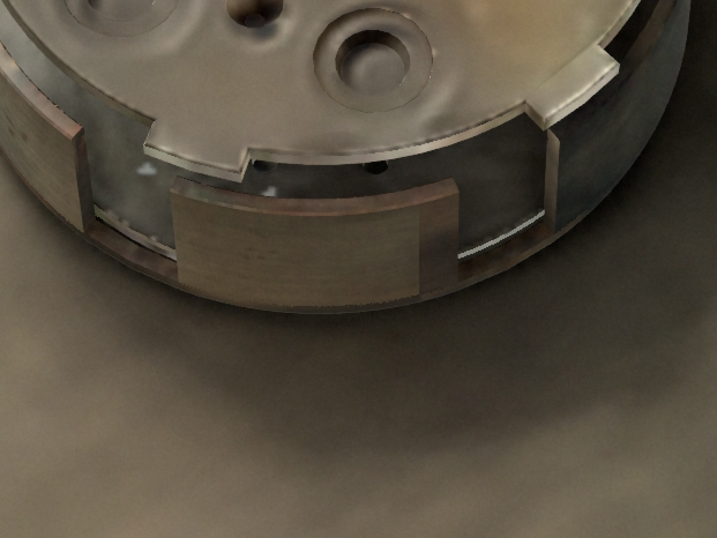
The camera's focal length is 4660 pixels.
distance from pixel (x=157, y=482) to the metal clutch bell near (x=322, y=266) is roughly 41 mm
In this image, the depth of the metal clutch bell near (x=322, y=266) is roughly 692 mm.
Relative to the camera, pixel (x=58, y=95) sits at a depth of 716 mm.
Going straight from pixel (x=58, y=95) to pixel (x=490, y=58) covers 76 mm.
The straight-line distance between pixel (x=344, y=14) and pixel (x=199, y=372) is 62 mm.
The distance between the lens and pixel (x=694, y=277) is 710 mm.
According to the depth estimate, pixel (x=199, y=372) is 704 mm from the camera.
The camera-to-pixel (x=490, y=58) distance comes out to 677 mm.
